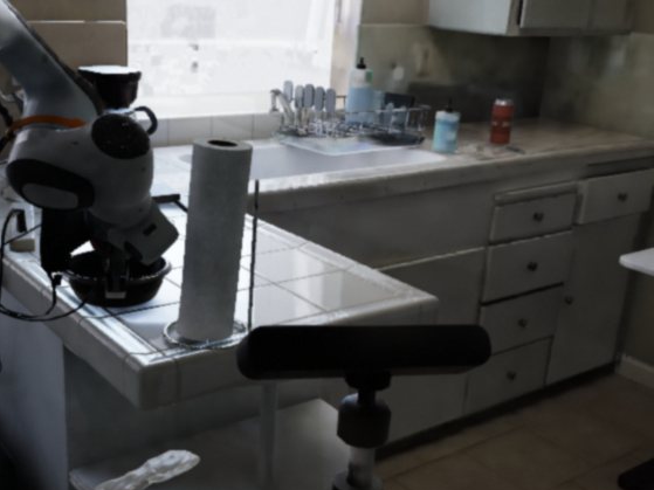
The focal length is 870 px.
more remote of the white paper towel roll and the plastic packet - The plastic packet
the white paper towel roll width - 0.08 m
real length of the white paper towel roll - 0.29 m
